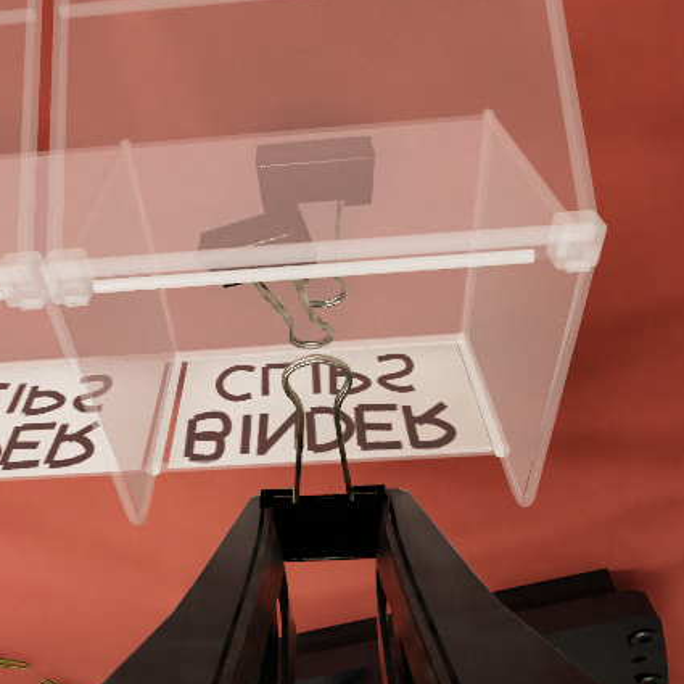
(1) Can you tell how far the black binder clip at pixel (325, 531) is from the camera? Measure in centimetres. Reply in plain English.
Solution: Estimated at 9.6 centimeters.
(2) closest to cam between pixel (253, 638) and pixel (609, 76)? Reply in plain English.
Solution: The nearer one is pixel (253, 638).
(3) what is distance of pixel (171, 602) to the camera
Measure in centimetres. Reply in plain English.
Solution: I'd estimate 25.6 centimeters.
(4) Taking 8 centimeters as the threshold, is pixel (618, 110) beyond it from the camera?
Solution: Yep
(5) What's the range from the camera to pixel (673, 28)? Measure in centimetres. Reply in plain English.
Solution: Pixel (673, 28) sits about 13.5 centimeters away.
